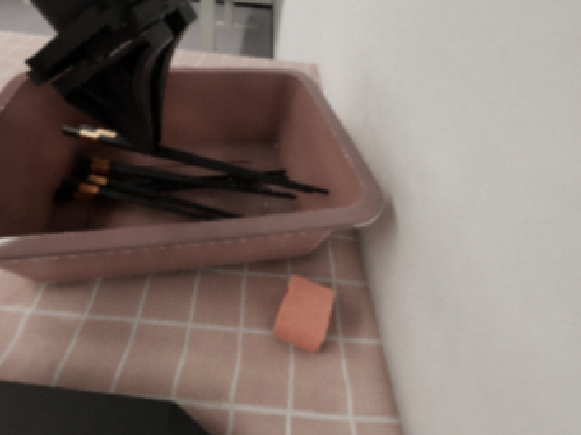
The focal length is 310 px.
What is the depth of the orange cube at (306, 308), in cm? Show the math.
Actual span: about 4.6 cm
Edges: (294, 345), (316, 283)
Span in pixels = sqrt((316 - 294)^2 + (345 - 283)^2) = 66 px
Depth = focal length * actual span / span in pixels = 310 * 4.6 / 66 = 21.6 cm
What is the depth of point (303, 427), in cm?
19.4
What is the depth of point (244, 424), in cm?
19.2
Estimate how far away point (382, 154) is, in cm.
26.1
